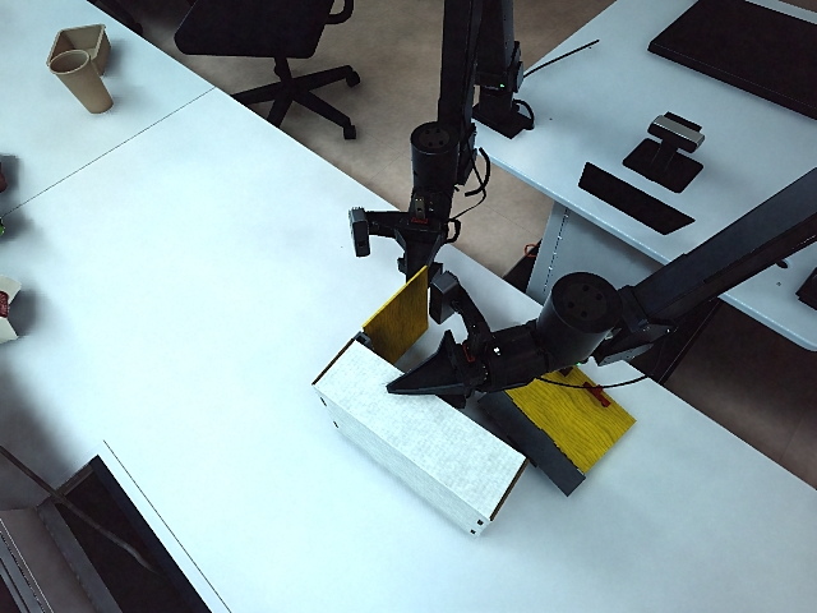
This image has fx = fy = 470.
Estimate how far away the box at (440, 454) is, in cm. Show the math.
Physical size ≈ 21.0 cm
Opposite edges: (323, 371), (504, 500)
Size in pixels = √((504 - 323)² + (500 - 371)²) = 222 px
Depth = focal length · physical size / size in pixels = 470 · 21.0 / 222 = 44.5 cm
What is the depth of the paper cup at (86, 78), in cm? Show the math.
Physical size ≈ 6.5 cm
Opposite edges: (71, 93), (95, 70)
Size in pixels = √((95 - 71)² + (93 - 70)²) = 33 px
Depth = focal length · physical size / size in pixels = 470 · 6.5 / 33 = 92.6 cm
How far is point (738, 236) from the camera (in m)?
0.392
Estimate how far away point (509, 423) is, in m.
0.583
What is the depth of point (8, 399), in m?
0.654
